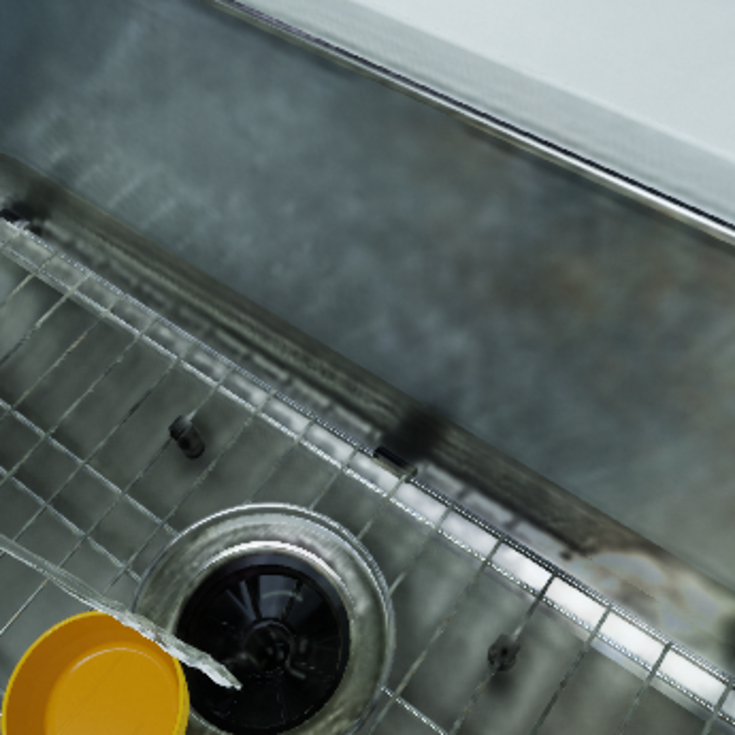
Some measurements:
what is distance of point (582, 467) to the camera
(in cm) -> 36.4
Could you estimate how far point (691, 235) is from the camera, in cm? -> 23.8
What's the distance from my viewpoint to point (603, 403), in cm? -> 32.1
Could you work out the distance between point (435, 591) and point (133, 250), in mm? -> 247
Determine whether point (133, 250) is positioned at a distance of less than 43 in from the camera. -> Yes.
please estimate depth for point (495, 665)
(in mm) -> 369
